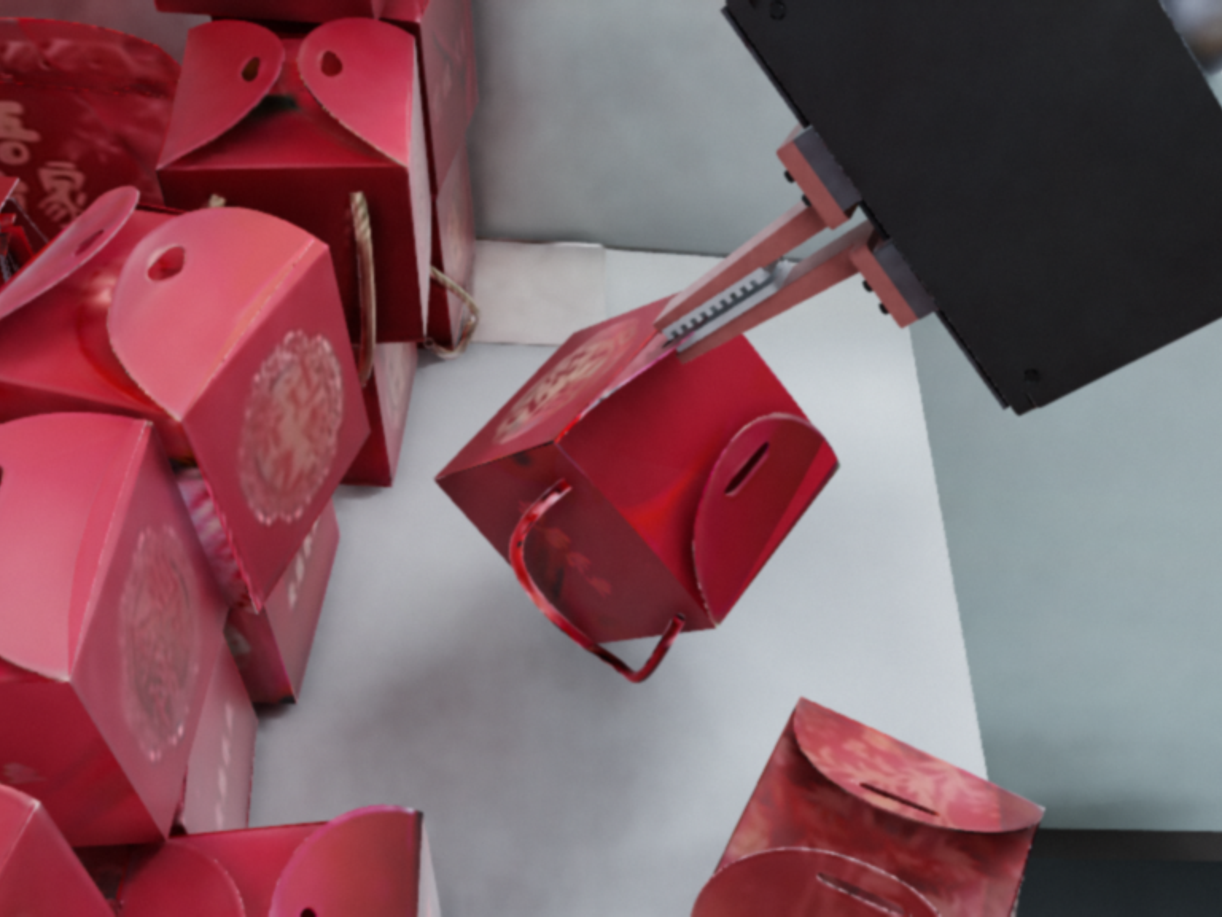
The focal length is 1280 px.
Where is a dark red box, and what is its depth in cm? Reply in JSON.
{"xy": [366, 328], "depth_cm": 51.4}
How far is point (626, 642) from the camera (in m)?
0.564
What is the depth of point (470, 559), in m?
0.583
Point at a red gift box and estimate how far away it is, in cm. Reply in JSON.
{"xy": [673, 465], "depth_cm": 43.9}
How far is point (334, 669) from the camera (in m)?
0.538
